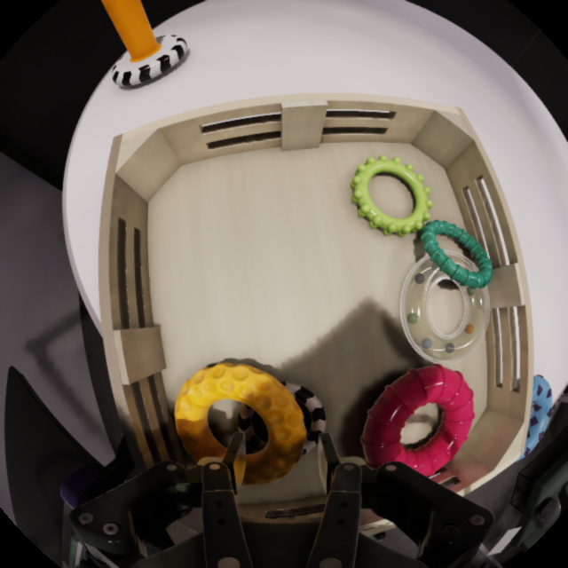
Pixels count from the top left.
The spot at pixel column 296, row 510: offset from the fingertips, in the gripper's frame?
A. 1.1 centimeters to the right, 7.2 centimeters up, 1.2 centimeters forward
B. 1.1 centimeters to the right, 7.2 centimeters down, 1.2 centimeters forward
B

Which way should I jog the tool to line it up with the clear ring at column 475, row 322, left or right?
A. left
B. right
B

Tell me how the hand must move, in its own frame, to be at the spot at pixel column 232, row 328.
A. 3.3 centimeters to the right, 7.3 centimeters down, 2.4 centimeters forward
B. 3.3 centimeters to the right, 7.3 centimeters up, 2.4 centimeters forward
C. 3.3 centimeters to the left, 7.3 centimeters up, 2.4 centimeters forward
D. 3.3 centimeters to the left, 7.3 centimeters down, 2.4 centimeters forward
C

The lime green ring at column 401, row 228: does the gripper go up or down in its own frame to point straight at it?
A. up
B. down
A

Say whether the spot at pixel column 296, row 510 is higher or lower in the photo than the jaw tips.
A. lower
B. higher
A

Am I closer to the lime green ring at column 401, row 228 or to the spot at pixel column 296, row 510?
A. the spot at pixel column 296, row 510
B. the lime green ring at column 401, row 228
A

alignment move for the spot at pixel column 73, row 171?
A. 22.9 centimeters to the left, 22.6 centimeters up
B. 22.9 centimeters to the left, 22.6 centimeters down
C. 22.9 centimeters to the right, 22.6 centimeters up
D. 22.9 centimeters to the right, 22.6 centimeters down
A

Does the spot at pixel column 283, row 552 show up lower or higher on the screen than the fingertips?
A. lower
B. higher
A

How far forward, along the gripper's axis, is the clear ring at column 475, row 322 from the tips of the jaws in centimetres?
0.6 centimeters

